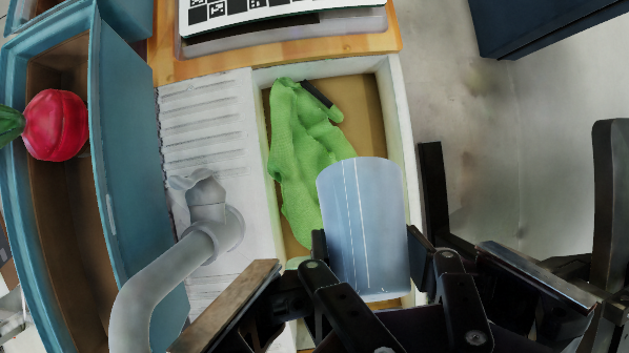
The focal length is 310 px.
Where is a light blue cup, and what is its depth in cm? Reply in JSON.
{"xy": [362, 196], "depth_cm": 14.4}
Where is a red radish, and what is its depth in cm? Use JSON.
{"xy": [41, 128], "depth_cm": 12.9}
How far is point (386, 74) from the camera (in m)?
0.327
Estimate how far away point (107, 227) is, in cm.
14.2
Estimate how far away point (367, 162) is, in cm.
15.0
